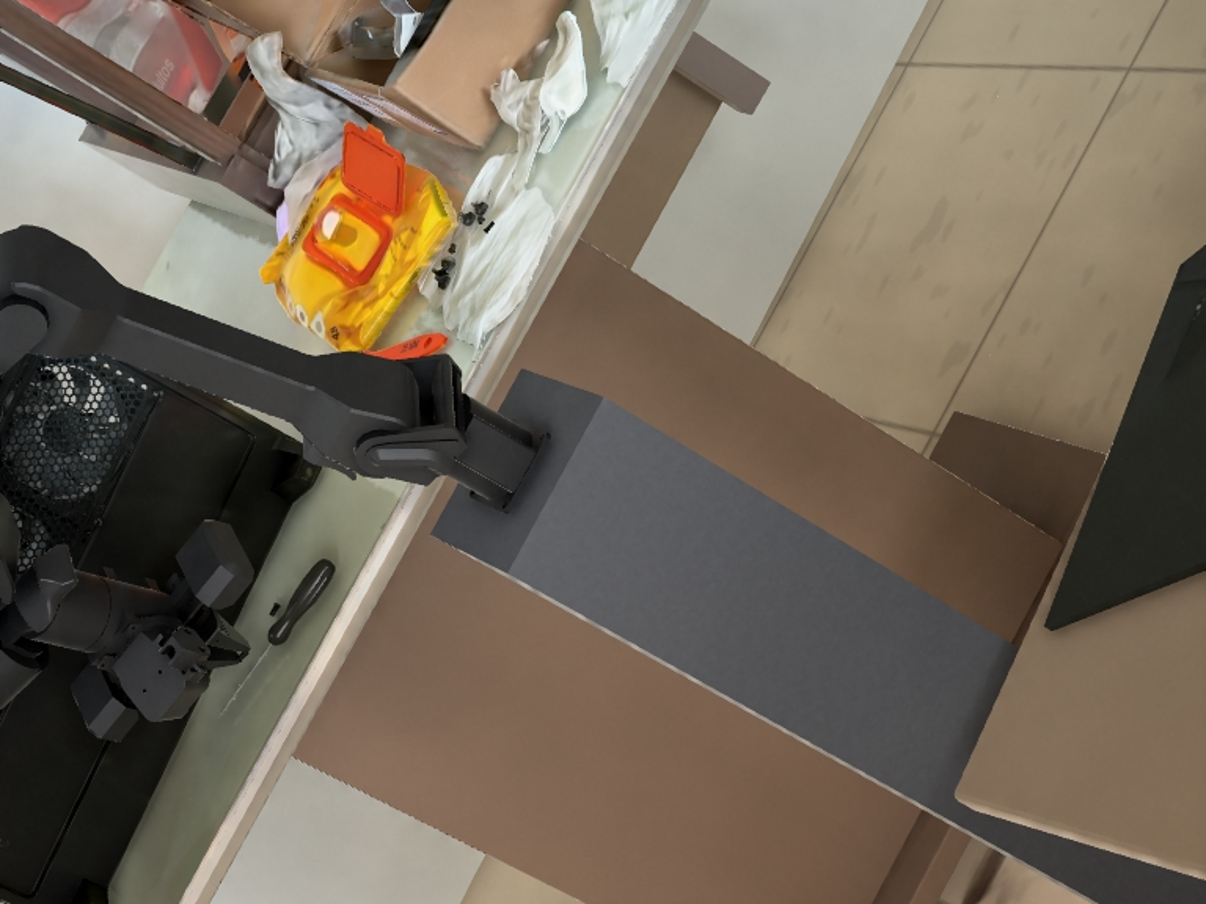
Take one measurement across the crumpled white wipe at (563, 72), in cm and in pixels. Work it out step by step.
Physical size ~ 9.4 cm
Opposite edges: (562, 126), (565, 11)
Size in the image = sqrt((565 - 562)**2 + (126 - 11)**2) = 115 px
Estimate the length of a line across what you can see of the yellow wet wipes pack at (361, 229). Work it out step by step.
Physical size ~ 16.4 cm
Opposite edges: (295, 323), (409, 163)
Size in the image = sqrt((409 - 295)**2 + (323 - 163)**2) = 196 px
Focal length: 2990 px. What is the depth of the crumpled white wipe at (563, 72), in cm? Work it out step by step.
Distance from the camera = focal length * physical size / size in the image = 2990 * 9.4 / 115 = 244.4 cm
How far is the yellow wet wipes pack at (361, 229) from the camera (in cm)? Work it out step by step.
Distance from the camera = focal length * physical size / size in the image = 2990 * 16.4 / 196 = 250.2 cm
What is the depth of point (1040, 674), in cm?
216.2
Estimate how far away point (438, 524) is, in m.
2.19
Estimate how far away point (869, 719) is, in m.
2.22
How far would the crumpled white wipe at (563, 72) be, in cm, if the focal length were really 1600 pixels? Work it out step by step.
Distance from the camera = focal length * physical size / size in the image = 1600 * 9.4 / 115 = 130.8 cm
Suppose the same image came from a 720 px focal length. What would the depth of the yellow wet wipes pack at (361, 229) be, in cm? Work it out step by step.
Distance from the camera = focal length * physical size / size in the image = 720 * 16.4 / 196 = 60.2 cm
